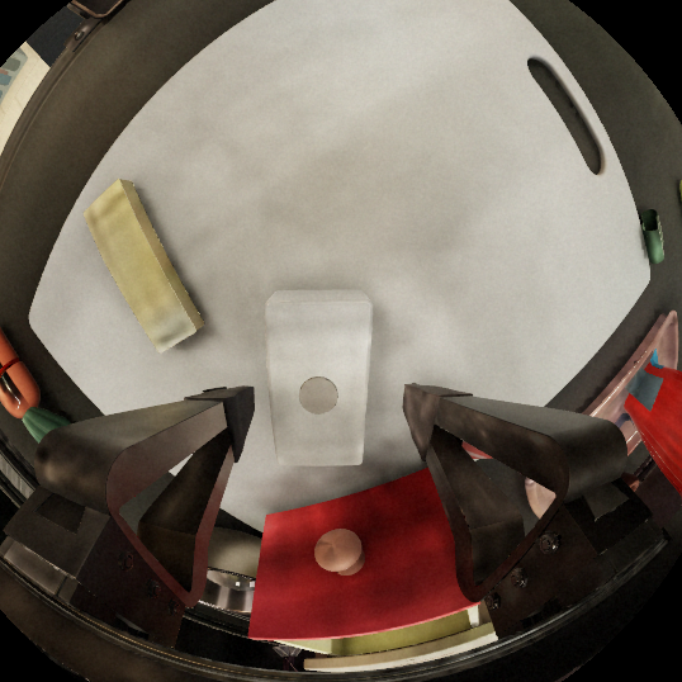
Prompt: Now find how far the red cup located at (x=639, y=396) is from the orange toy carrot located at (x=6, y=365). A rough figure will do.
Response: 20 inches

Prompt: Is the gap between the camera and the orange toy carrot located at (x=6, y=365) smaller than 3 inches? Yes or no?
Response: no

Prompt: Estimate the camera's range to the pale yellow block located at (x=167, y=322). A rough figure will do.
Response: 4 inches

Prompt: Along the viewing direction, how far away is the spot at (x=373, y=550)? A rough figure will do.
Response: 5 inches

Prompt: does the red cup located at (x=639, y=396) exceed 4 inches in distance from the camera
Yes or no?
Response: yes

Prompt: Tell me the distance from the viewpoint to the white rectangular block located at (x=335, y=401). A rough figure will do.
Response: 4 inches

